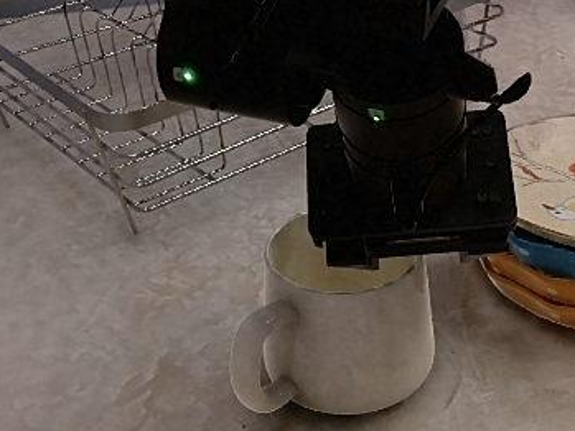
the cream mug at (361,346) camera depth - 53.4 cm.
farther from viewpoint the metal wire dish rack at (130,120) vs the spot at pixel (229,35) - The metal wire dish rack at (130,120).
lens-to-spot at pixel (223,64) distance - 40.7 cm.
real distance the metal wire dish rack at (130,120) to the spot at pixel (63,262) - 12.7 cm.
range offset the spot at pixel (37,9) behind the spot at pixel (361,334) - 70.1 cm.
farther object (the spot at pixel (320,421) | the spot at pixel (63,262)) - The spot at pixel (63,262).
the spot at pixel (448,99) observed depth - 39.2 cm.
